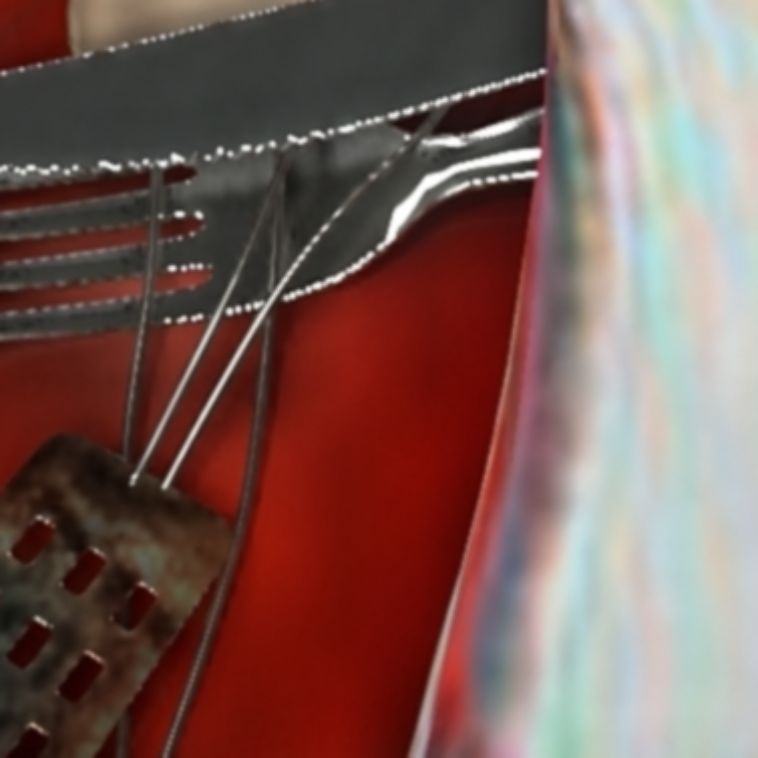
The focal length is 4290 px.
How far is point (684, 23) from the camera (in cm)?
47.7
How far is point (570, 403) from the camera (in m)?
0.479
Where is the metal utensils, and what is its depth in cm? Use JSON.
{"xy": [125, 529], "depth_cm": 50.0}
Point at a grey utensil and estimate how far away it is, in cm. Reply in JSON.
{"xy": [310, 79], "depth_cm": 50.9}
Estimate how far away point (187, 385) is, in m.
0.505
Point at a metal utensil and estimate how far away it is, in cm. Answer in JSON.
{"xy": [264, 364], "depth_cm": 50.6}
